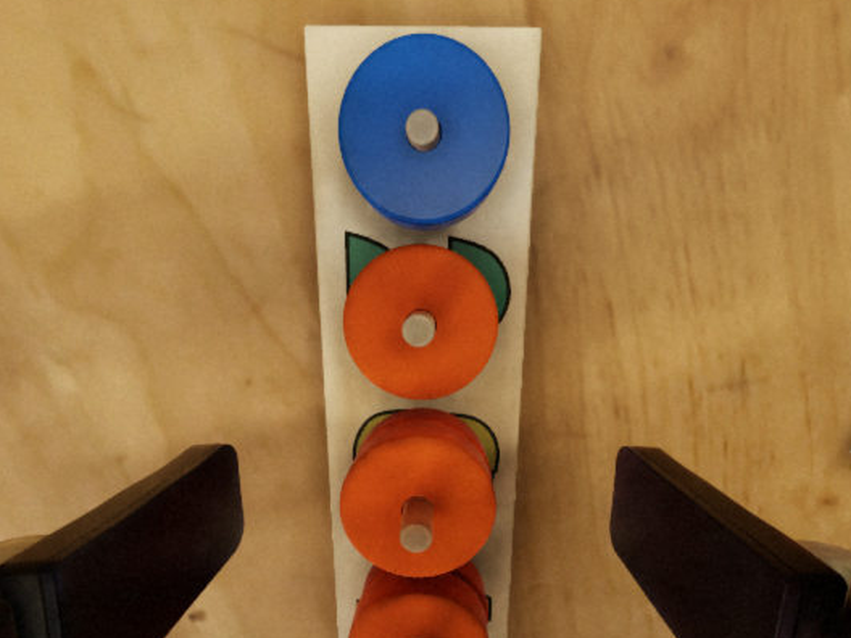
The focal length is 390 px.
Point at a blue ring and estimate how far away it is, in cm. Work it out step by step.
Pixel: (415, 66)
Edge pixels: (344, 91), (502, 170)
Span in pixels = √((502 − 344)² + (170 − 91)²) = 177 px
Actual span ≈ 3.6 cm
Depth = focal length × actual span / span in pixels = 390 × 3.6 / 177 = 7.9 cm
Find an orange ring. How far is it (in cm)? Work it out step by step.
Pixel: (464, 526)
Edge pixels: (340, 499), (496, 499)
Span in pixels = 496 − 340 = 156 px
Actual span ≈ 3.6 cm
Depth = focal length × actual span / span in pixels = 390 × 3.6 / 156 = 9.0 cm
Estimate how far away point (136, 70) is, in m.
0.098
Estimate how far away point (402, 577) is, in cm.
10.0
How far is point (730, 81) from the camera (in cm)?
9.9
